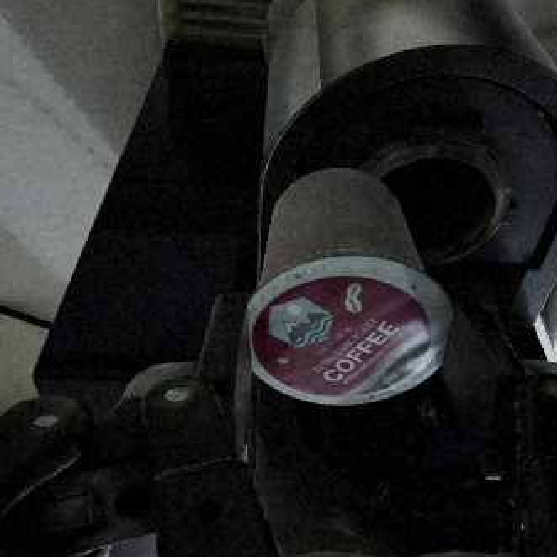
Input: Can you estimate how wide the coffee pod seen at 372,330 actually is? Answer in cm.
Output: roughly 4.4cm
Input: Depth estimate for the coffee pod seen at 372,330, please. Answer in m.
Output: roughly 0.132m
